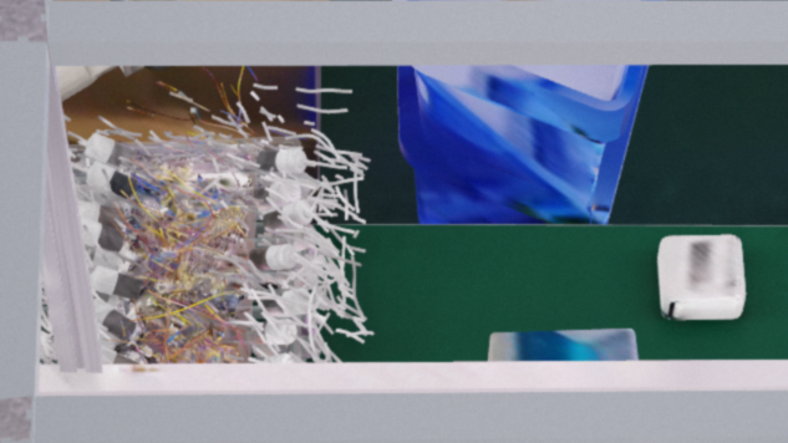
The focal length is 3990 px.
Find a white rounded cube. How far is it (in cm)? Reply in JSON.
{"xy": [700, 268], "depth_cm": 443.9}
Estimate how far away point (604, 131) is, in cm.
470.8
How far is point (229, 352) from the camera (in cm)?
429.9
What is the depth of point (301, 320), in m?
4.33
